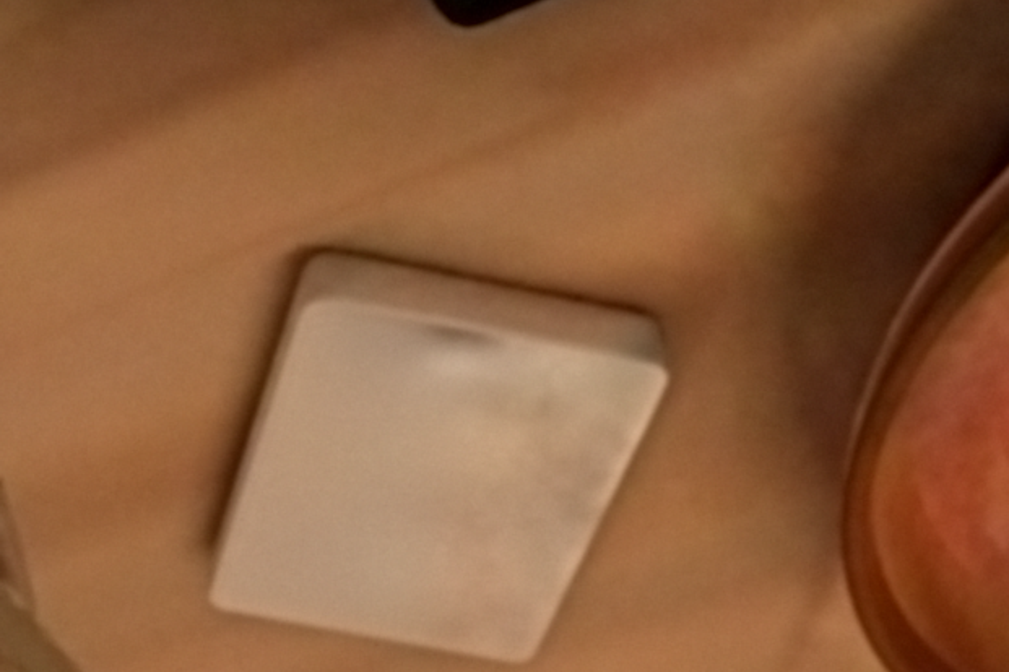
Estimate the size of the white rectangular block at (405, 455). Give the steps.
Actual span ≈ 7.5 cm
Opposite edges: (253, 425), (610, 497)
Apparent span = √((610 - 253)² + (497 - 425)²) = 364 px
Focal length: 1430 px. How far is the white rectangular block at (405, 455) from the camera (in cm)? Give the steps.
Depth = focal length · actual span / apparent span = 1430 · 7.5 / 364 = 29.5 cm
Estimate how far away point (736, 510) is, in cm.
33.5
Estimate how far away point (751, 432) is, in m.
0.320
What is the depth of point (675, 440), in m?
0.320
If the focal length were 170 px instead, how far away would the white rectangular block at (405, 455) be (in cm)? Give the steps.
Depth = focal length · actual span / apparent span = 170 · 7.5 / 364 = 3.5 cm
